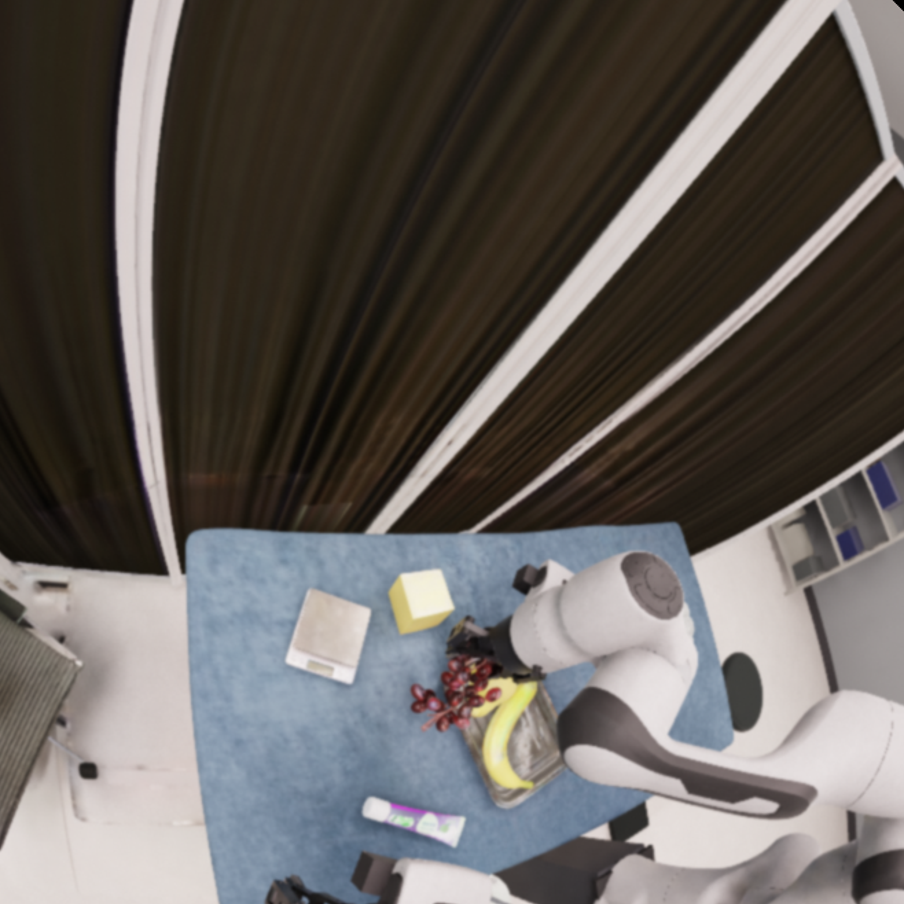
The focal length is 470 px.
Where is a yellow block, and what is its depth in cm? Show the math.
Position in the image: (421, 598)
Edges: (393, 607), (447, 591)
Size in the image = sqrt((447 - 393)^2 + (607 - 591)^2) = 56 px
Physical size ≈ 9.0 cm
Depth = focal length * physical size / size in the image = 470 * 9.0 / 56 = 75.5 cm
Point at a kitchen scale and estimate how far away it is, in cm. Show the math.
Position in the image: (340, 624)
Edges: (295, 625), (362, 646)
Size in the image = sqrt((362 - 295)^2 + (646 - 625)^2) = 70 px
Physical size ≈ 10.5 cm
Depth = focal length * physical size / size in the image = 470 * 10.5 / 70 = 70.5 cm
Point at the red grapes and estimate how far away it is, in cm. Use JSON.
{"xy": [423, 699], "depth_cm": 57.4}
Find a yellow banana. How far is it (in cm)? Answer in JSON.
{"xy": [500, 731], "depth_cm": 66.3}
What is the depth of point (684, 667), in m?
0.36
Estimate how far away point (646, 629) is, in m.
0.35
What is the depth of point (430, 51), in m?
0.27
